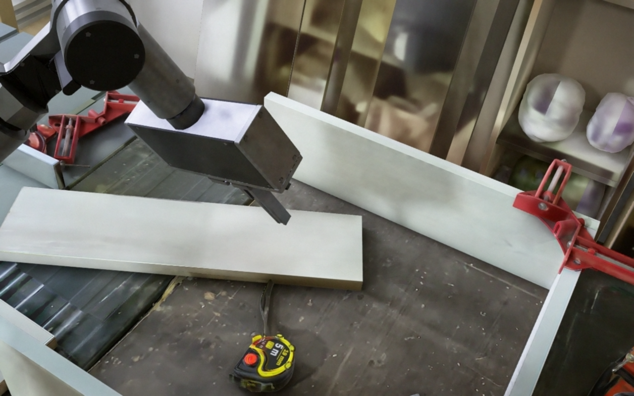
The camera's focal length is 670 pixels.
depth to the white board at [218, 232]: 896 mm.
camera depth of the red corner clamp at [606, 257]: 761 mm.
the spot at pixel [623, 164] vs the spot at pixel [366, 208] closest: The spot at pixel [366, 208].
